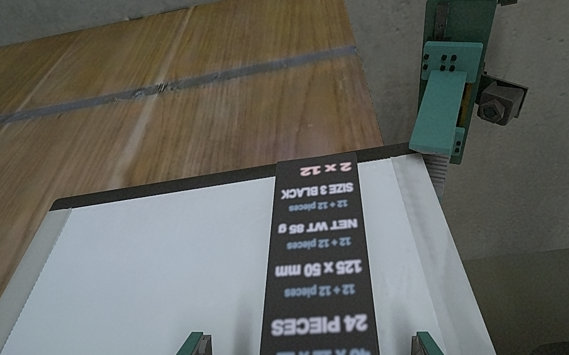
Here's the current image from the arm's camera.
Query: From this vantage point, how far off is the black box at x=323, y=249? (in inches) No need to be exact.
Result: Roughly 6 inches.
Query: Could you estimate how far the spot at pixel x=197, y=57 is from the camera? (in inches) No need to be exact.
Result: Roughly 17 inches.
Query: What distance separates the spot at pixel x=474, y=346 from the camera? (in inches) No need to be exact.
Result: Roughly 6 inches.
